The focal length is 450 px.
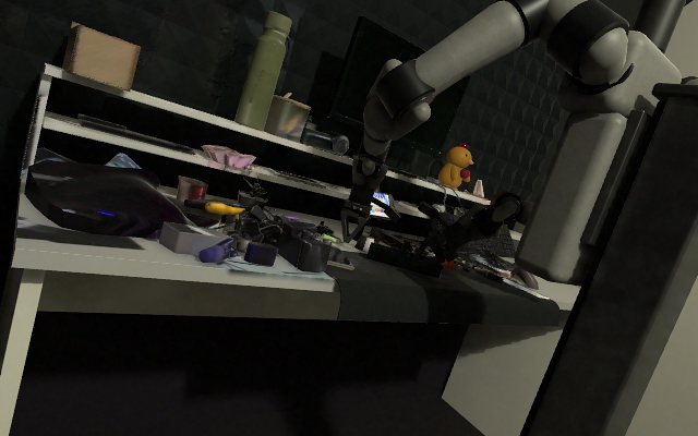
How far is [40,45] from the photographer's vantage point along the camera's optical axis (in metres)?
0.956

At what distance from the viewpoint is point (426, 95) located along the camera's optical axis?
724 mm

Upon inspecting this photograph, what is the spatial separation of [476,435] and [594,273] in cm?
146.2

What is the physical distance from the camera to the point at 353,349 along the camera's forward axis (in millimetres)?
1763

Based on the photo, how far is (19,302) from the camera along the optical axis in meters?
0.609

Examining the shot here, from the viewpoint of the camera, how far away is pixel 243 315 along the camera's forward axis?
1346 millimetres

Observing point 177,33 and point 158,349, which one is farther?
point 158,349

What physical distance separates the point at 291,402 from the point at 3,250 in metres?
1.050

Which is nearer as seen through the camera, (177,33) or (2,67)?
(2,67)

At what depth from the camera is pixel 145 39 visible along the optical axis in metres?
1.058

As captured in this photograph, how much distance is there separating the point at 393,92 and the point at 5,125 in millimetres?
841

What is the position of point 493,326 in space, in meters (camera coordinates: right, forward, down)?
(0.635, 1.991, 0.477)

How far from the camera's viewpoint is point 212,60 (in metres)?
1.150

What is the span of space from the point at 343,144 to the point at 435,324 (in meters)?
1.113

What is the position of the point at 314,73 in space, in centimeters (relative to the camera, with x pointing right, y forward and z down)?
(-10.0, 132.4, -42.2)

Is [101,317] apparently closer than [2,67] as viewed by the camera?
No

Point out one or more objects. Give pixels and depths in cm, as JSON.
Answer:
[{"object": "grey box", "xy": [178, 233], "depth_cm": 70.8}, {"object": "desk mat", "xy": [471, 302], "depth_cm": 106.3}, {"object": "black bag", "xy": [92, 207], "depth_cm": 69.5}, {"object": "green bottle", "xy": [261, 67], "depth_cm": 104.8}]

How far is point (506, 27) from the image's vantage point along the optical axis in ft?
2.258
